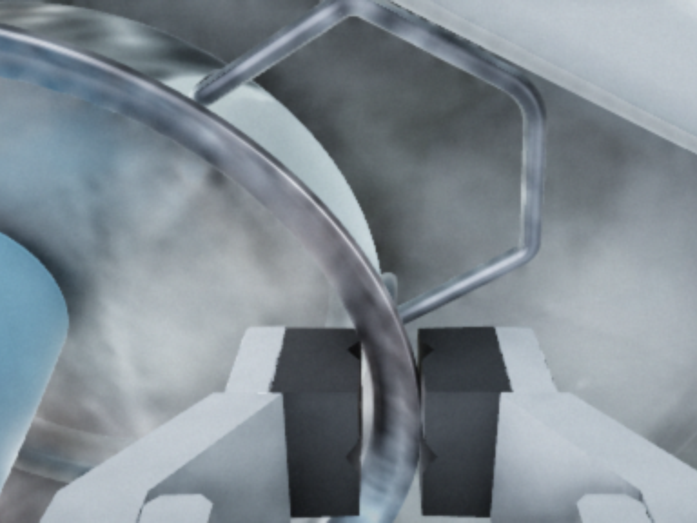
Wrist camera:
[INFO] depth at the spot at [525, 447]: 7.5cm
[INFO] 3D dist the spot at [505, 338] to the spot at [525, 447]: 1.6cm
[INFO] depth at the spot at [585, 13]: 4.3cm
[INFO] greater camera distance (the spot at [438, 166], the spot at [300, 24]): the spot at [438, 166]
